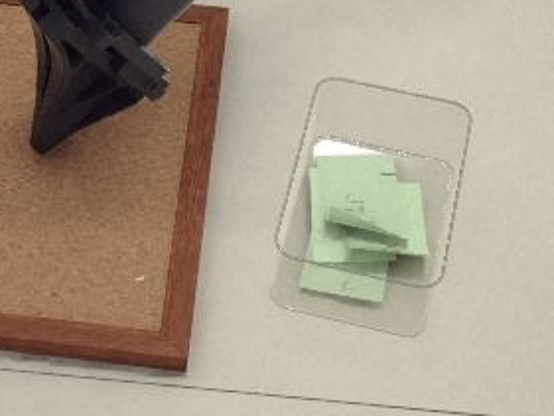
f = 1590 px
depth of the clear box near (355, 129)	1066 millimetres
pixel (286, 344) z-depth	973 millimetres
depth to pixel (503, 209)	1053 millimetres
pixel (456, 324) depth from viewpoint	994 millimetres
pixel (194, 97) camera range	1072 millimetres
